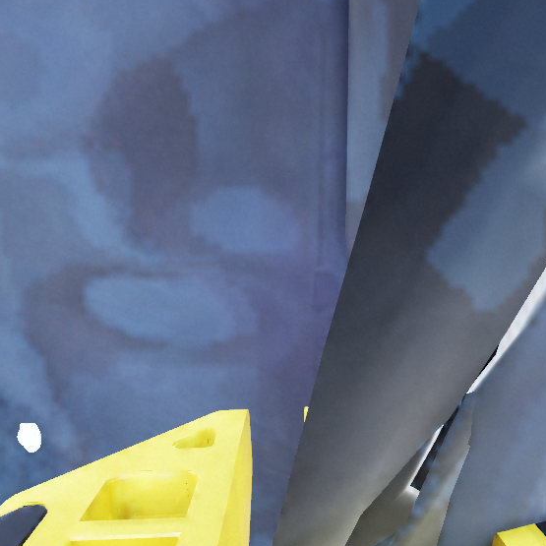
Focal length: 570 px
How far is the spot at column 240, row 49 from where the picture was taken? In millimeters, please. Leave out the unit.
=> 179
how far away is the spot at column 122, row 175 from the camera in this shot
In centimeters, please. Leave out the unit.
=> 19.8
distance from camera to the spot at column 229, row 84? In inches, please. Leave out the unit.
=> 7.3
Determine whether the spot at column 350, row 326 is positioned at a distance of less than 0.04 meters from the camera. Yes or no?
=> Yes.
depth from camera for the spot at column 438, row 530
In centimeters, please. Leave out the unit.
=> 5.2
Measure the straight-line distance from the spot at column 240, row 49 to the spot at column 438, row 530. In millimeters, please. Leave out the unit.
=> 160
